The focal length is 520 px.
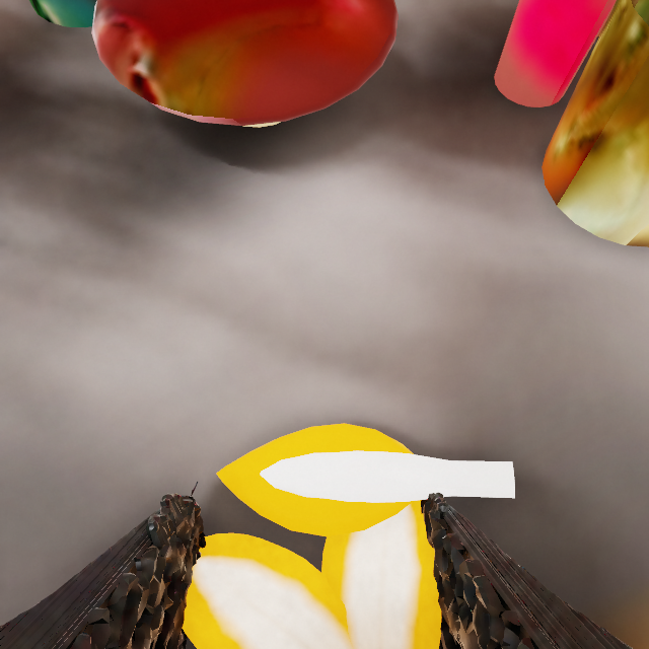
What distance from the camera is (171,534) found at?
0.255 ft

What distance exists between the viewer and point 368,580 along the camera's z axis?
87mm

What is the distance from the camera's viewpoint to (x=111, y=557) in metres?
0.068

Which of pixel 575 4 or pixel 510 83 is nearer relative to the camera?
pixel 575 4

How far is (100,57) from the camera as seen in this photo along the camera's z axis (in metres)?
0.110

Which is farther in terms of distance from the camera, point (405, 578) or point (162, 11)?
point (162, 11)

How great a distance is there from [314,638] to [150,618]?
0.028 metres

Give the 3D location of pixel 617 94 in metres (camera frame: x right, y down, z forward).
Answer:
(0.061, -0.048, 0.109)

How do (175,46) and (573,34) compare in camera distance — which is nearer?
(175,46)

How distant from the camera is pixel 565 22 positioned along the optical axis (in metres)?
0.132

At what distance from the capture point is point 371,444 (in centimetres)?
9.9

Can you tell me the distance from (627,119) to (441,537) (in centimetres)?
9.3

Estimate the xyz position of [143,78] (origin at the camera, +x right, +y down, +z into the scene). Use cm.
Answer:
(-3.6, -4.9, 10.4)

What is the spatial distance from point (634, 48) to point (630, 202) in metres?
0.034

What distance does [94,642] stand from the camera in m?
0.054

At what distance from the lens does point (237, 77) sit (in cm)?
10.3

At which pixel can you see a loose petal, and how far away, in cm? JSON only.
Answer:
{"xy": [301, 482], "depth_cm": 9.5}
